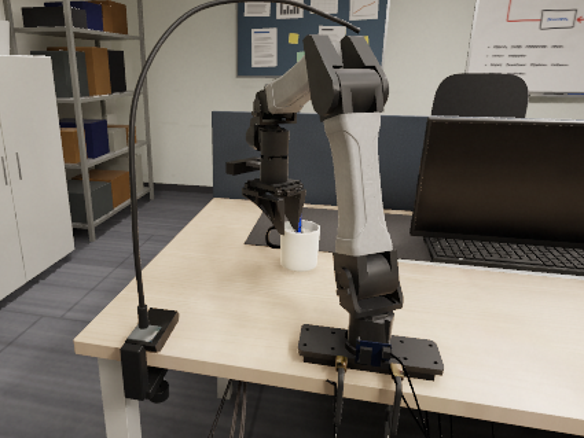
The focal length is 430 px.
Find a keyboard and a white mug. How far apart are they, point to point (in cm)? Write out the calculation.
Keyboard: pixel (531, 256), depth: about 94.7 cm
White mug: pixel (300, 245), depth: about 89.0 cm
Difference across the image: about 51.2 cm
Depth difference = 94.7 - 89.0 = 5.7 cm
Straight-line distance = sqrt(difference across the image^2 + depth difference^2) = sqrt(51.2^2 + 5.7^2) = 51.5 cm
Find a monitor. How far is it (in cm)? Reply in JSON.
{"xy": [502, 162], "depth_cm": 94.1}
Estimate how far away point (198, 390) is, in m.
1.62
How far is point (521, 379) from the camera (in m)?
0.60
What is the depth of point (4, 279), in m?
2.17
